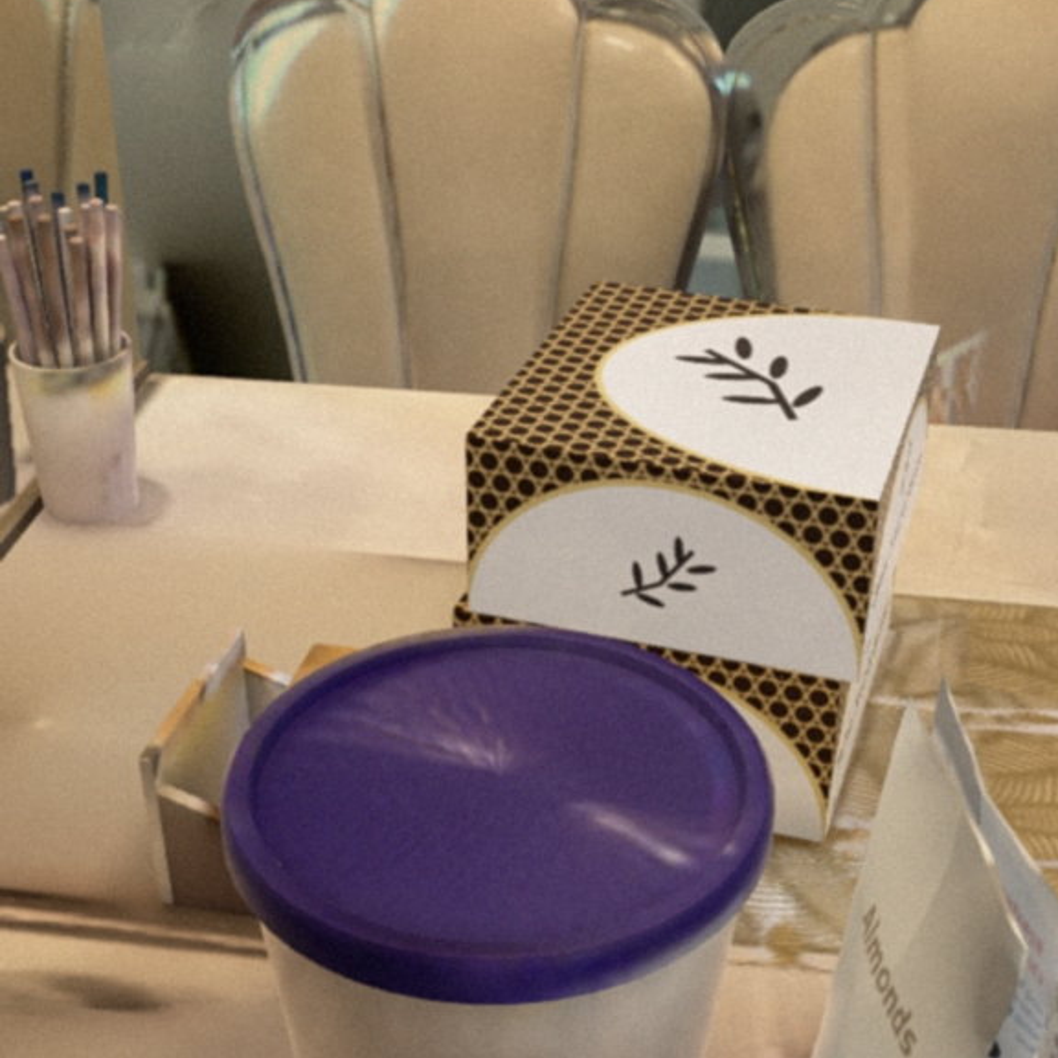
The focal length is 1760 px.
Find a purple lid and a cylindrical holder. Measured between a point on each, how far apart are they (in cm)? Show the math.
Purple lid: pixel (607, 792), depth ≈ 67.3 cm
Cylindrical holder: pixel (76, 489), depth ≈ 120.1 cm
Offset in the image plane ≈ 37.8 cm
Depth offset = 120.1 - 67.3 = 52.8 cm
Distance = sqrt(offset in the image plane^2 + depth offset^2) = sqrt(37.8^2 + 52.8^2) = 64.9 cm
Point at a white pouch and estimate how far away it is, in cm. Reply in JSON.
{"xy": [888, 1027], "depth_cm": 65.6}
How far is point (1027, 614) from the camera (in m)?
1.135
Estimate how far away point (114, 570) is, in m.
1.167
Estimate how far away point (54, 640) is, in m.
1.094
